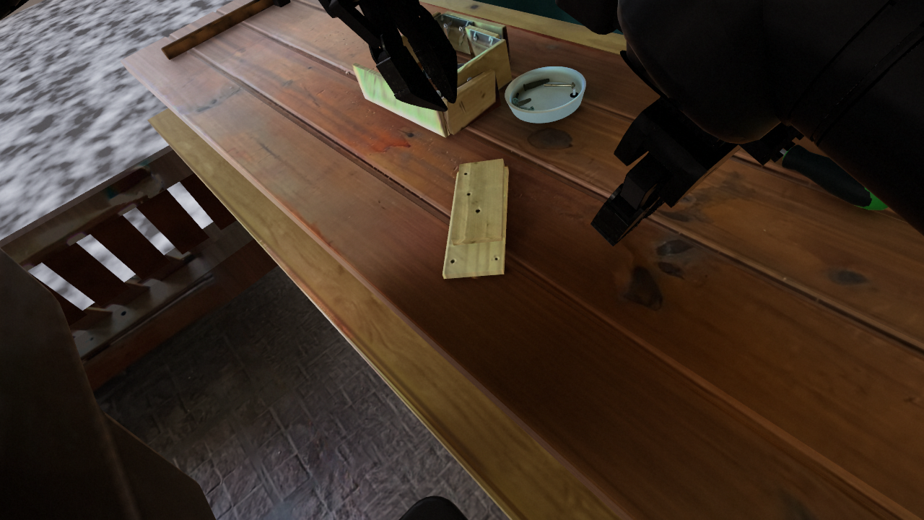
1. Which is further into the scene, the white bowl or the drilled wooden board?
the white bowl
2. Would the light wooden block located at (483,199) go between two walls 13 cm apart?
yes
3. Judging from the image, how far is the drilled wooden board located at (482,256) from the white bowl located at (548,100) (cm)? A rough figure will do.
around 27 cm
